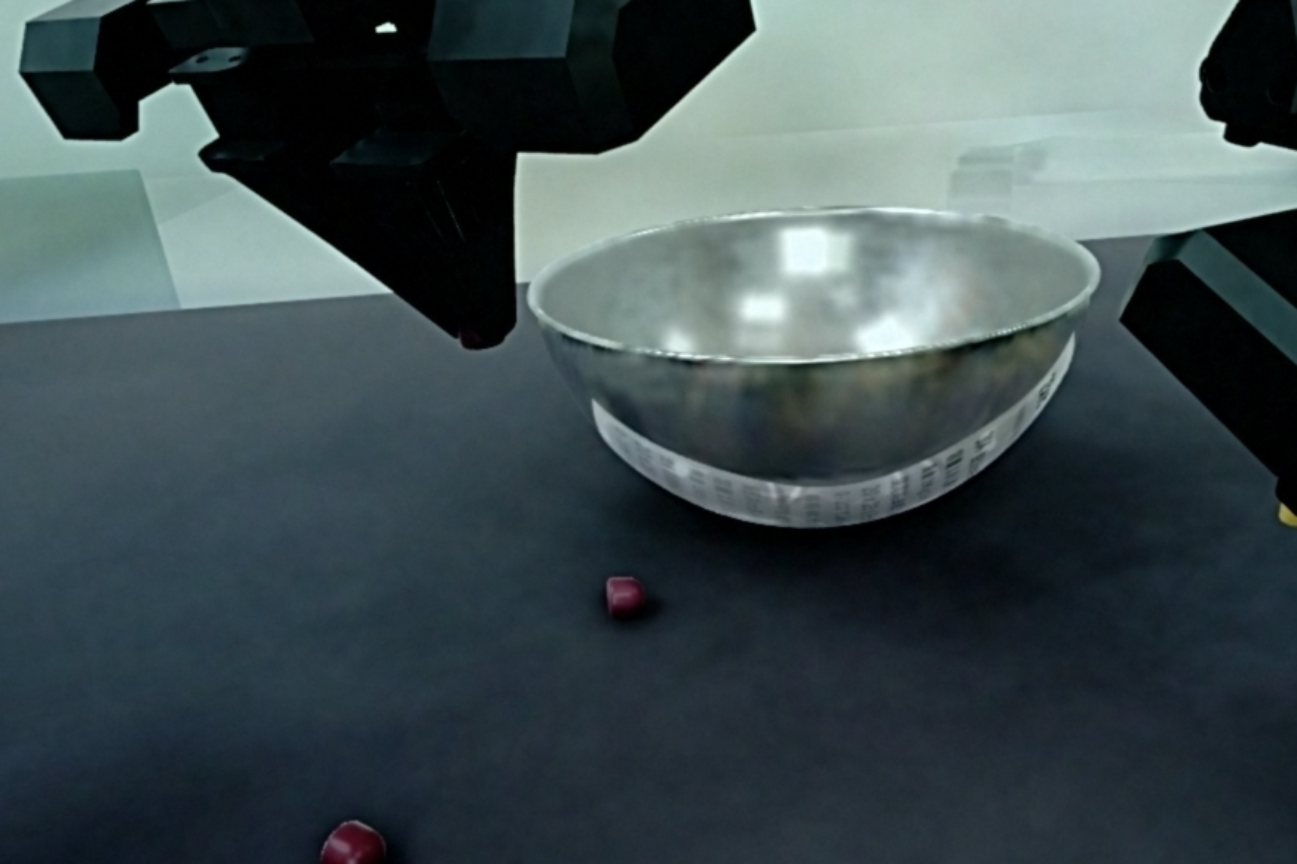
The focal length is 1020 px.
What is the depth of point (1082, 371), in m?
0.53
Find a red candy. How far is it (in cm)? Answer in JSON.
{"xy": [358, 851], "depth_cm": 24.2}
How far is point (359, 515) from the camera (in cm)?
42.5
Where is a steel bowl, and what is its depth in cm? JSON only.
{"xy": [867, 373], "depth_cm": 29.6}
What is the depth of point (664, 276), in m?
0.47
